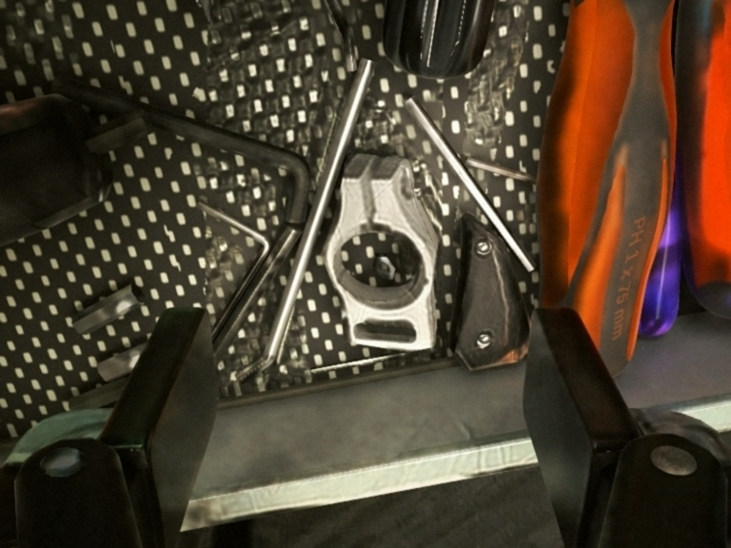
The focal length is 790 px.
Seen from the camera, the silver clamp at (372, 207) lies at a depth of 20.5 cm.
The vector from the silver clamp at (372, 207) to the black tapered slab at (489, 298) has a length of 4.4 cm.
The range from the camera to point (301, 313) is 23.1 cm.
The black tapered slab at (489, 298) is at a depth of 22.1 cm.
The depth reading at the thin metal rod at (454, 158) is 21.1 cm.
